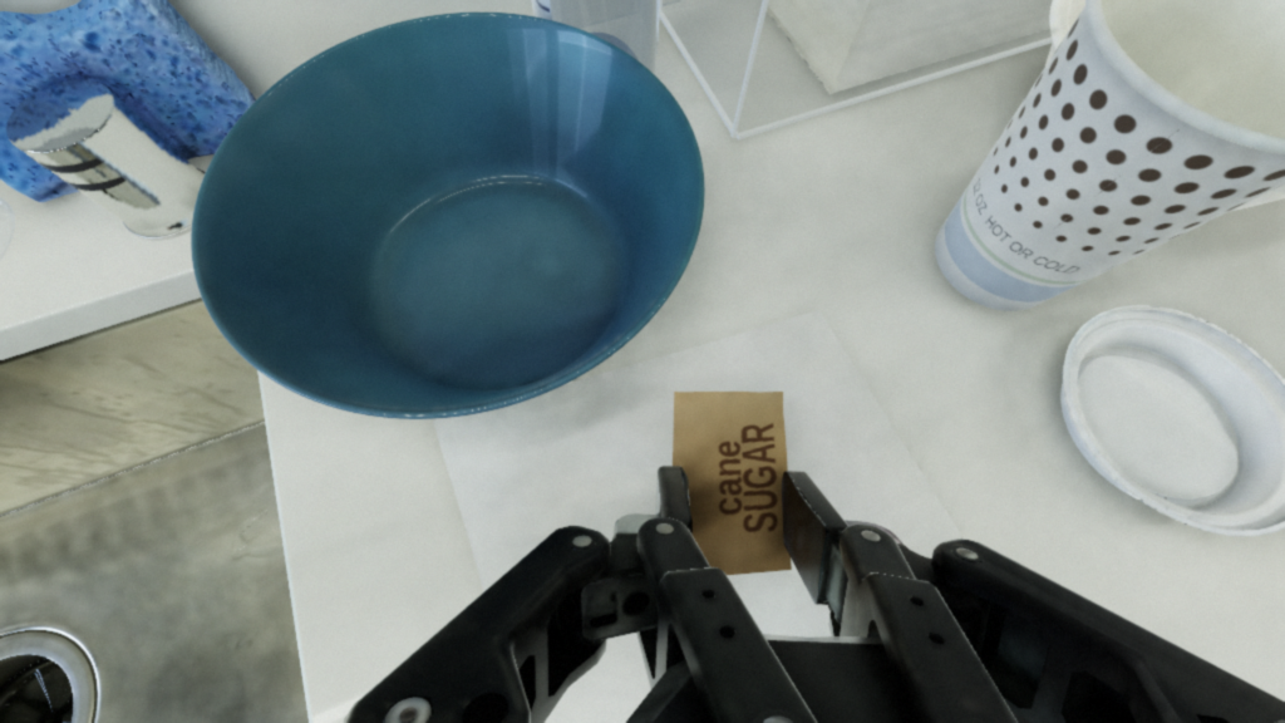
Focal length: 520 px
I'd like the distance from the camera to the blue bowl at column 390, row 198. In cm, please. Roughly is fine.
24 centimetres
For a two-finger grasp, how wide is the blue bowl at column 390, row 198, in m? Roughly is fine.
0.18 metres
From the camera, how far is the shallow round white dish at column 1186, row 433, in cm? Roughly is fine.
21 centimetres
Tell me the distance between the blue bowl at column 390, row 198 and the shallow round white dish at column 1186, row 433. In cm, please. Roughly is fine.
36 centimetres
